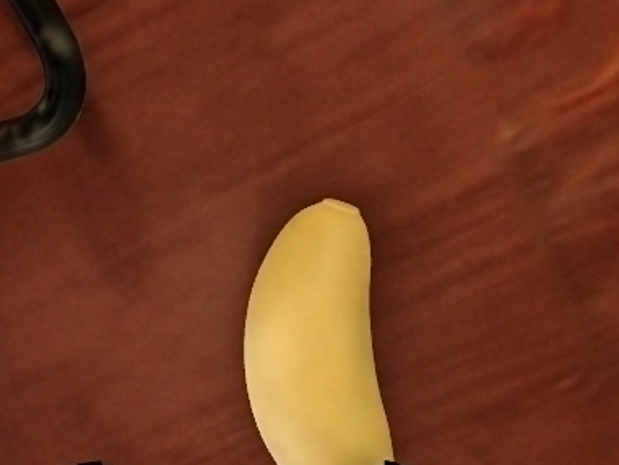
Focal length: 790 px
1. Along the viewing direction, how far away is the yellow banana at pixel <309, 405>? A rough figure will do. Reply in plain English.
Seen from the camera, the yellow banana at pixel <309, 405> lies at a depth of 19 centimetres.
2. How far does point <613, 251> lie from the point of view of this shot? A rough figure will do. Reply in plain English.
In camera coordinates, point <613, 251> has a depth of 22 centimetres.
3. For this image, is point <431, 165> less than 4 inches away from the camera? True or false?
false
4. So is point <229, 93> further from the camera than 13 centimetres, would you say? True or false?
true
